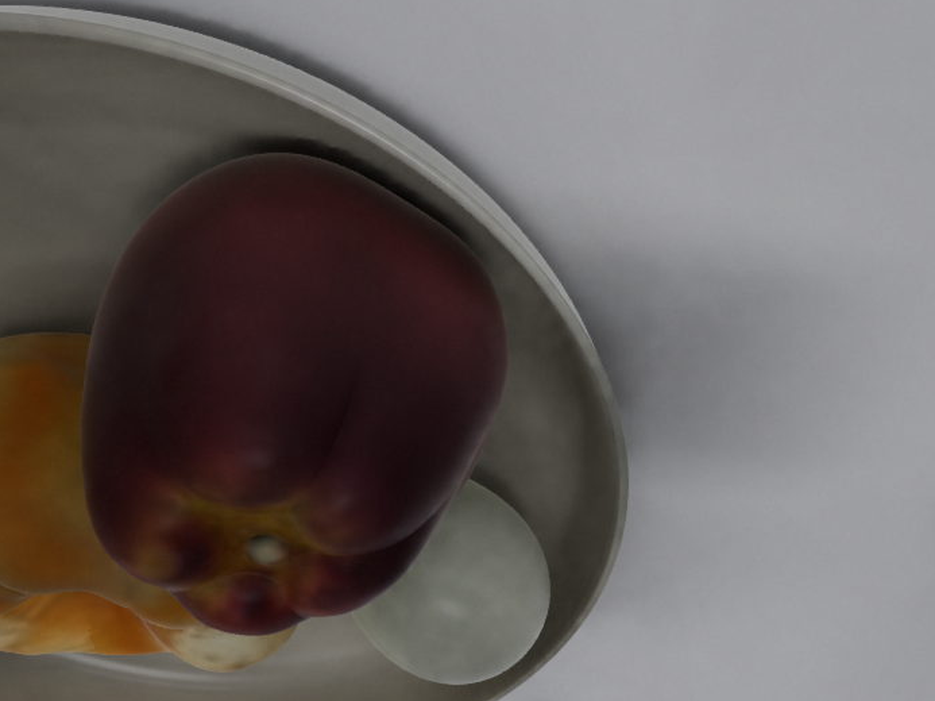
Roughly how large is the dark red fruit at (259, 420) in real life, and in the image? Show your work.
Actual span ≈ 7.4 cm
Edges: (157, 585), (400, 197)
Apparent span = √((400 − 157)² + (585 − 197)²) = 458 px
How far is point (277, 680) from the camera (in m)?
0.256
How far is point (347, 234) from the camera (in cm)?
12.3
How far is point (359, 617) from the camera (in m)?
0.188
